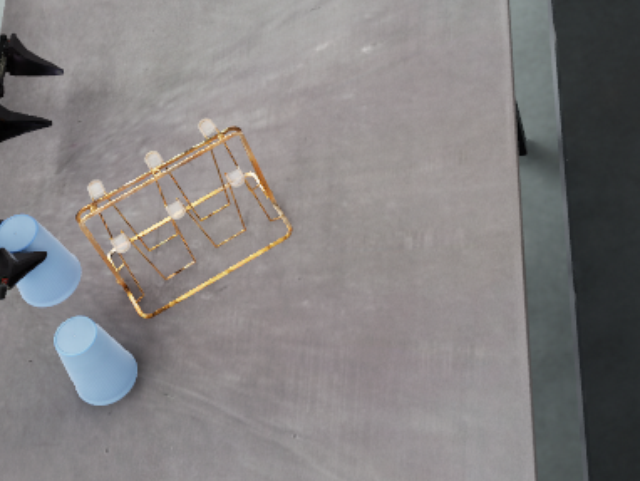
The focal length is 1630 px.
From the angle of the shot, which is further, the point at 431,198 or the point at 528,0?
the point at 528,0

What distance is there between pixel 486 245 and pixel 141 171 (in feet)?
1.681

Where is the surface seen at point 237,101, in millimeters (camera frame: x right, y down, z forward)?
(-116, -194, 2277)

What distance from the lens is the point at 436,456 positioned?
6.233ft

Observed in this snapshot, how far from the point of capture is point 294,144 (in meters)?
2.209

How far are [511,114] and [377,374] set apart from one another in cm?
40.9

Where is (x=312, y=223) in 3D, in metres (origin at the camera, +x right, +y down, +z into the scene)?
(-0.010, -0.022, 2.129)

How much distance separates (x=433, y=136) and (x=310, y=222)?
199mm

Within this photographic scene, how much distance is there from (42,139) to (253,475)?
0.654 metres

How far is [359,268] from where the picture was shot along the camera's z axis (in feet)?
6.796

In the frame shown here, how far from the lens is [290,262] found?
2.104m

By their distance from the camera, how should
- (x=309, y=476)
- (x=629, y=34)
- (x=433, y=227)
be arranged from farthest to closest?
(x=629, y=34) > (x=433, y=227) > (x=309, y=476)

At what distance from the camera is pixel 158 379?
2.058 metres

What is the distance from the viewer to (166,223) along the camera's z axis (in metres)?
2.191

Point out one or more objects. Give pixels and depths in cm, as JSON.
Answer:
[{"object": "blue cup", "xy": [42, 289], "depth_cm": 200.4}, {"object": "gold wire cup rack", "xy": [123, 245], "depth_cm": 200.6}]

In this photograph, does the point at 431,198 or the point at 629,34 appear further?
the point at 629,34

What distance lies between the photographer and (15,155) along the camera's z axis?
7.641 ft

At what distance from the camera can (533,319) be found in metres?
2.834
